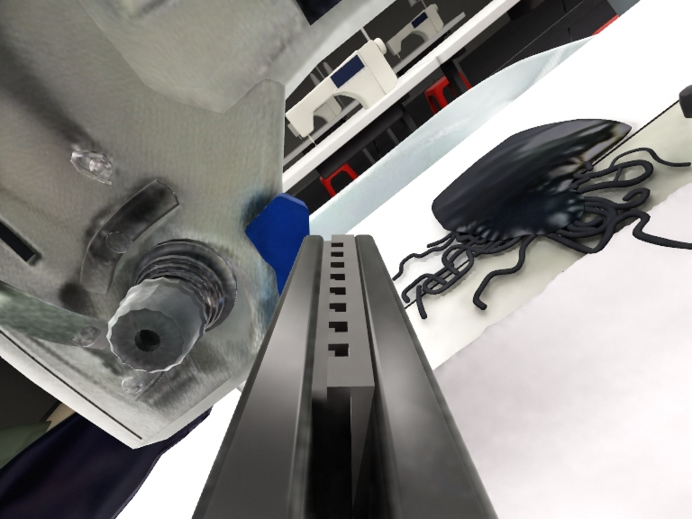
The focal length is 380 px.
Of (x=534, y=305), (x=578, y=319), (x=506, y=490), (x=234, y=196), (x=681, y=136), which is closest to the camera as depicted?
(x=234, y=196)

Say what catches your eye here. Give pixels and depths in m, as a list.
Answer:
- sewing machine tension knob (162, 326): 0.075 m

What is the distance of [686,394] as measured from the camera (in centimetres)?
11.4

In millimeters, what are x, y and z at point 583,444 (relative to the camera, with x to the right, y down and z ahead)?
(75, 59, 121)

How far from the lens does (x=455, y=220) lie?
11.36 inches

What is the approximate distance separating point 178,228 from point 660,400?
0.150 meters

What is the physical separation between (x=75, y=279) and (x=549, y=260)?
20.6 cm

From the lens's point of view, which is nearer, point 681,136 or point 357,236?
point 357,236

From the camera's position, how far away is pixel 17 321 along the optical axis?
0.293ft

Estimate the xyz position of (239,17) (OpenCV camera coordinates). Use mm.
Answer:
(-24, -54, 85)

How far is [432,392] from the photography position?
31 mm

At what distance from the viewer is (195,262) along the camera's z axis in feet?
0.305

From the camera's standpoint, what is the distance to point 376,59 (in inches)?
67.73

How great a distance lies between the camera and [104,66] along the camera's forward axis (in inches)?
3.35

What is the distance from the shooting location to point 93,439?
0.410m

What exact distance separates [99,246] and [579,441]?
0.153m

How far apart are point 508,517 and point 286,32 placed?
0.150 m

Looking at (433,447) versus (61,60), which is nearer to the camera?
(433,447)
